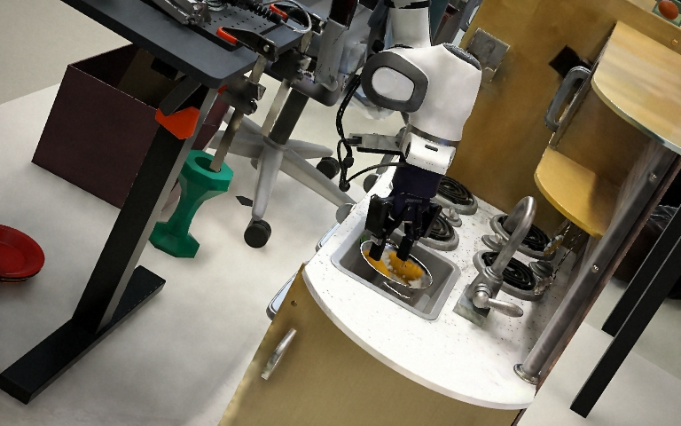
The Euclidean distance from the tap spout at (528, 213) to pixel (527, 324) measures 0.7 ft.
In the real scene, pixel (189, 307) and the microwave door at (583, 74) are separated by 3.6 ft, point to point.
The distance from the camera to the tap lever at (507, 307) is 6.8 ft.
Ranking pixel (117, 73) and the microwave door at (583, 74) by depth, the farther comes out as pixel (117, 73).
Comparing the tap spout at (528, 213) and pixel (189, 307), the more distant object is pixel (189, 307).
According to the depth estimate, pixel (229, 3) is 7.7 ft from the camera.
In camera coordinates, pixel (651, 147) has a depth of 6.8 ft.
